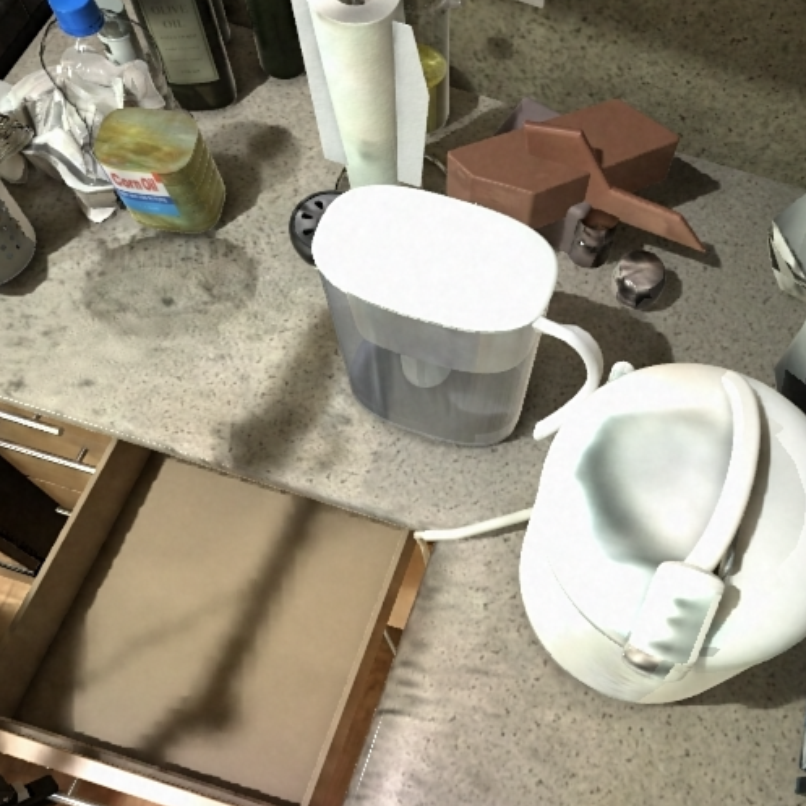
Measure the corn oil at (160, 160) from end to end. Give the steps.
Physical size ≈ 24.0 cm
Opposite edges: (88, 35), (201, 231)
Size in pixels = √((201 - 88)² + (231 - 35)²) = 226 px
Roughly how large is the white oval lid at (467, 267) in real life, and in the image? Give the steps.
Physical size ≈ 21.0 cm
Opposite edges: (318, 225), (552, 292)
Size in pixels = √((552 - 318)² + (292 - 225)²) = 243 px
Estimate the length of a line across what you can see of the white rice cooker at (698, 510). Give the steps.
Physical size ≈ 30.3 cm
Opposite edges: (647, 703), (735, 371)
Size in pixels = √((735 - 647)² + (703 - 371)²) = 343 px
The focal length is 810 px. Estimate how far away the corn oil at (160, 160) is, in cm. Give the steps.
Depth = focal length × physical size / size in pixels = 810 × 24.0 / 226 = 86.0 cm
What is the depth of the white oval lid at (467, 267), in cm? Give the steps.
Depth = focal length × physical size / size in pixels = 810 × 21.0 / 243 = 70.0 cm
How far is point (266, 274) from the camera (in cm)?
96.3
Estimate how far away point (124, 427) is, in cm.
87.7
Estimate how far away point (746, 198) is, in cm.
106.5
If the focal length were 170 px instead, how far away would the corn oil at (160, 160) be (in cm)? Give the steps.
Depth = focal length × physical size / size in pixels = 170 × 24.0 / 226 = 18.1 cm
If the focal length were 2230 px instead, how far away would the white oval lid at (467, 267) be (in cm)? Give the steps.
Depth = focal length × physical size / size in pixels = 2230 × 21.0 / 243 = 192.7 cm
